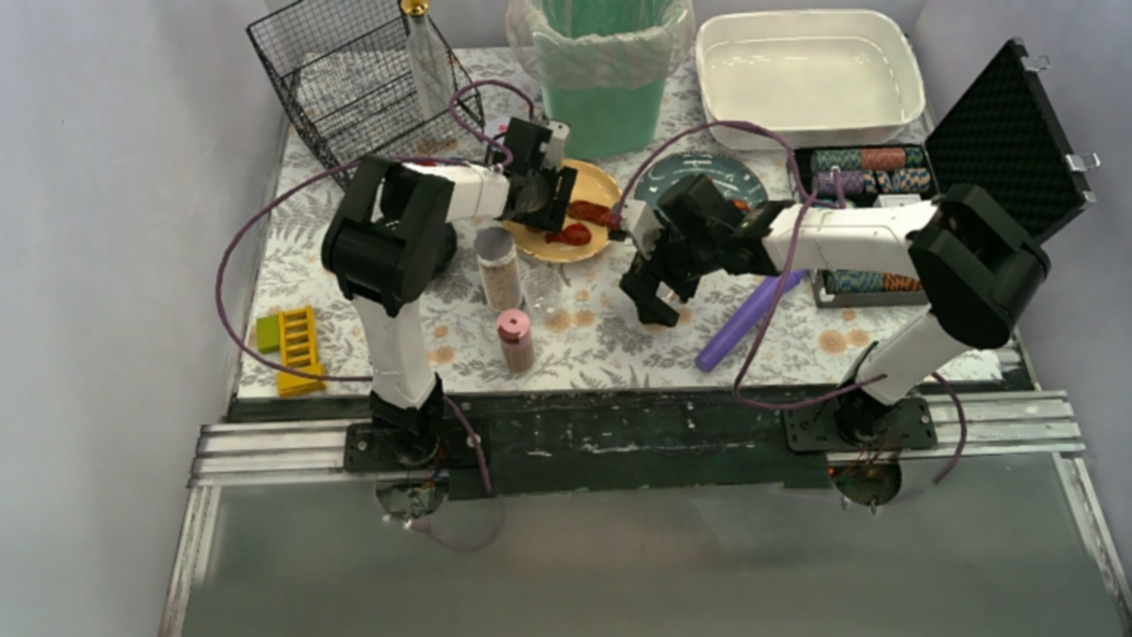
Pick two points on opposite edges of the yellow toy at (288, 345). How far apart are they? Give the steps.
Real size ~ 8.6 cm
Edge pixels: (259, 351), (316, 340)
Size in the image = sqrt((316 - 259)**2 + (351 - 340)**2) = 58 px
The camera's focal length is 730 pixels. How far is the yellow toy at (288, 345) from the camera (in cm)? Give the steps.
Depth = focal length * real size / size in the image = 730 * 8.6 / 58 = 108.2 cm
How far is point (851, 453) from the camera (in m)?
1.002
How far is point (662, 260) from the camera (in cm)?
96.3
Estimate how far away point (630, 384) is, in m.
1.054
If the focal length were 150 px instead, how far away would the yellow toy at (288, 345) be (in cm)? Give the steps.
Depth = focal length * real size / size in the image = 150 * 8.6 / 58 = 22.2 cm
